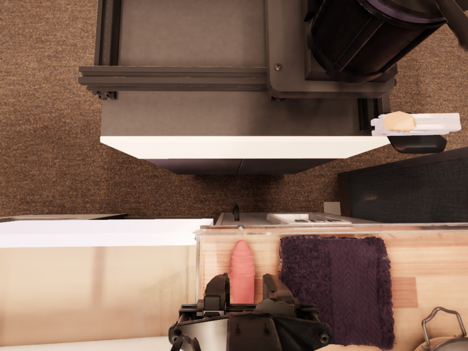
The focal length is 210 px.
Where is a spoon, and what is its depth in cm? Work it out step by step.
Pixel: (241, 266)
Endpoints: (231, 271), (254, 271)
Size in pixels = 254 - 231 = 23 px
Actual size ≈ 2.3 cm
Depth = focal length * actual size / size in pixels = 210 * 2.3 / 23 = 21.0 cm
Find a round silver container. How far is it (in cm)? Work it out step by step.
Pixel: (460, 344)
Endpoints: (422, 328), (464, 328)
Size in pixels = 464 - 422 = 42 px
Actual size ≈ 3.8 cm
Depth = focal length * actual size / size in pixels = 210 * 3.8 / 42 = 19.0 cm
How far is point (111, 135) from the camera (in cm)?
26.9
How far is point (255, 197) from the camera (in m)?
0.749
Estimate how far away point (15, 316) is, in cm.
29.0
